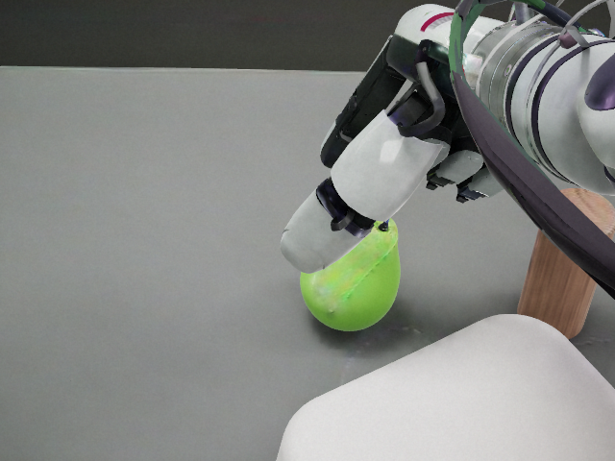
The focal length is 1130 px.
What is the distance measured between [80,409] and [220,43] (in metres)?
1.132

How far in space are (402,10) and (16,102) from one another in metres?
0.919

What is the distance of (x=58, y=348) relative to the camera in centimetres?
72.9

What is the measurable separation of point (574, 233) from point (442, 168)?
326 millimetres

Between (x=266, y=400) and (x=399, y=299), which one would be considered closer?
(x=266, y=400)

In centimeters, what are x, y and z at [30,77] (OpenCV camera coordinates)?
(-22.5, -12.5, 91.7)

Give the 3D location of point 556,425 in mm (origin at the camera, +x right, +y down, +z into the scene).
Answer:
(131, 103, 591)

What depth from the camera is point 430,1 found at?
5.543ft

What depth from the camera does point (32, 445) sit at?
67.8 centimetres

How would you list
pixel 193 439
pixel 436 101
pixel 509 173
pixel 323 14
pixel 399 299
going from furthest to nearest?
1. pixel 323 14
2. pixel 399 299
3. pixel 193 439
4. pixel 436 101
5. pixel 509 173

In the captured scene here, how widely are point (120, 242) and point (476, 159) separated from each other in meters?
0.299

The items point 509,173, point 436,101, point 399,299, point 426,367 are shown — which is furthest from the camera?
point 399,299

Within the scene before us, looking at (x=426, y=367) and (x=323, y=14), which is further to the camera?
(x=323, y=14)

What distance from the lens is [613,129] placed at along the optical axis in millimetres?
344

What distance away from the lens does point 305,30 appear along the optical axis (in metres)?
1.732

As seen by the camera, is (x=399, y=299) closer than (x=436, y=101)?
No

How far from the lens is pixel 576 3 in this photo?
1.686m

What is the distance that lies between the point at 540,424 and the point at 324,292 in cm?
17.4

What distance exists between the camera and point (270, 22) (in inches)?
67.85

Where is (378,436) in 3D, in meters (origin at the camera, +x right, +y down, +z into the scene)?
(0.036, 0.106, 0.582)

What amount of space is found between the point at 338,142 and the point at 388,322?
14.7 centimetres

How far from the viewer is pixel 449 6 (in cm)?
169.5

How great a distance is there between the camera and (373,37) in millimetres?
1740
